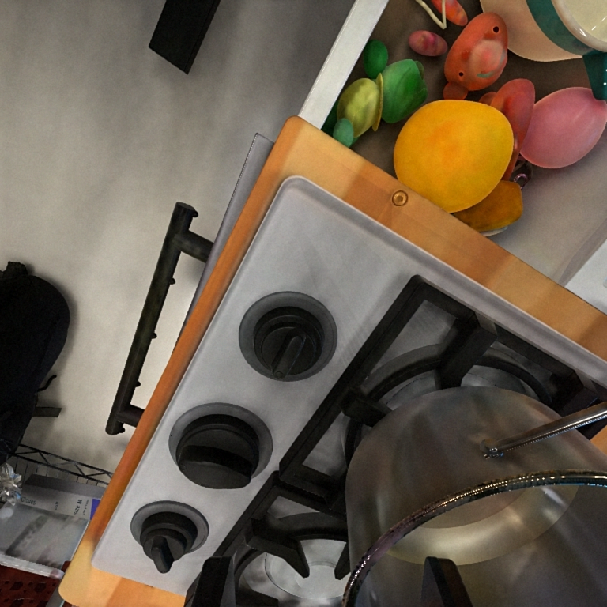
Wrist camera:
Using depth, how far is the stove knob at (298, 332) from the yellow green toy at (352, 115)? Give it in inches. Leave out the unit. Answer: 4.9
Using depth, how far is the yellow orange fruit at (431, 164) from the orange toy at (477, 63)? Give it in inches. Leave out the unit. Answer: 2.6
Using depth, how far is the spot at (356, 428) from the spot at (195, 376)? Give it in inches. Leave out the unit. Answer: 3.5
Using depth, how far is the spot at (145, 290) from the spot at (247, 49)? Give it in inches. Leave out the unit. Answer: 20.5
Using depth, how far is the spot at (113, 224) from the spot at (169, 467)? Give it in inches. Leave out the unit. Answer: 26.0
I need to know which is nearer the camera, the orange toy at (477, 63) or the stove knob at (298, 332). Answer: stove knob
